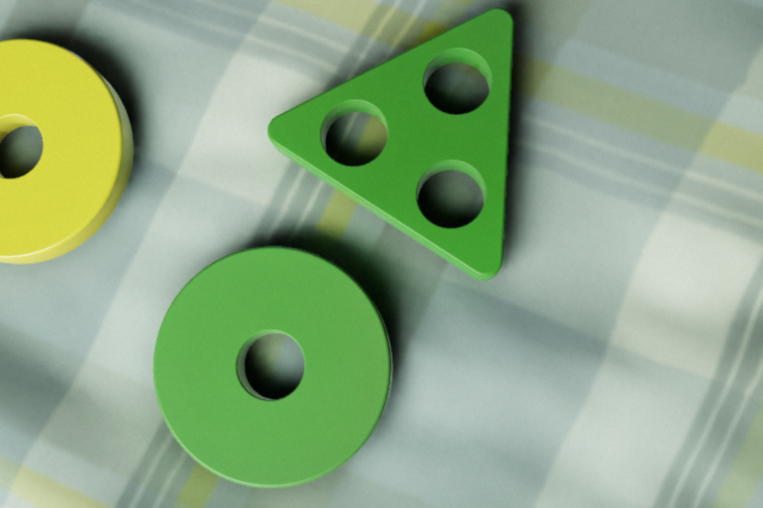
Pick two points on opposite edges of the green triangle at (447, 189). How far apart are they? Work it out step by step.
True size ≈ 4.6 cm
Edge pixels: (383, 62), (492, 278)
Size in pixels = √((492 − 383)² + (278 − 62)²) = 242 px
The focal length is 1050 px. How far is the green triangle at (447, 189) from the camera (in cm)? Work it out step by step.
Distance from the camera = focal length × true size ÷ size in pixels = 1050 × 4.6 ÷ 242 = 20.0 cm
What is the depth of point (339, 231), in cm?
20.7
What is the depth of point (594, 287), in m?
0.20
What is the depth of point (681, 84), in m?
0.20
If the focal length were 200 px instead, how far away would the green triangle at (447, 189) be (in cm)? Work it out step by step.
Distance from the camera = focal length × true size ÷ size in pixels = 200 × 4.6 ÷ 242 = 3.8 cm
